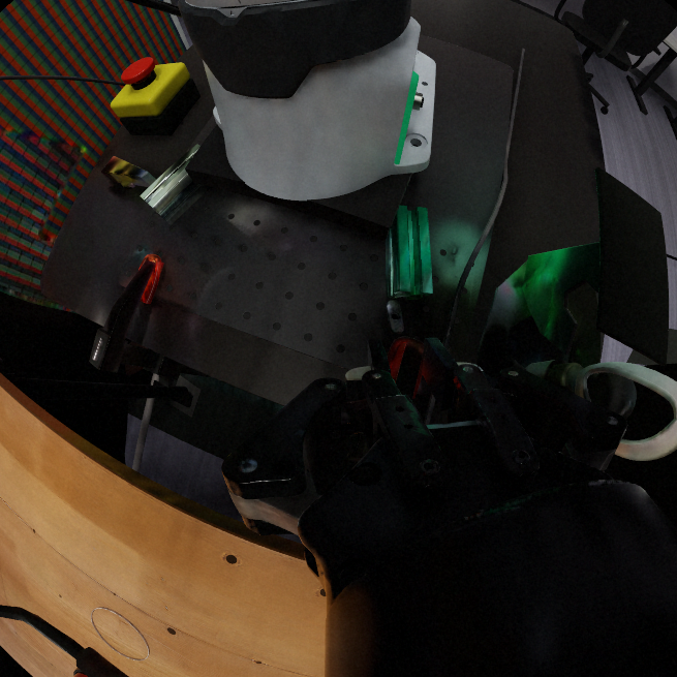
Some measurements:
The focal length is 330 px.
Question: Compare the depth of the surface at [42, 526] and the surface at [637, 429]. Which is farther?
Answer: the surface at [637, 429]

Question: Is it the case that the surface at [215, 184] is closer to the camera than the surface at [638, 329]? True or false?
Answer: false

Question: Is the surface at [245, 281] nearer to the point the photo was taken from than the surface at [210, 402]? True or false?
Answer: true

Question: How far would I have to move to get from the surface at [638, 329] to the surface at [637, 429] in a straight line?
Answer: around 63.3cm

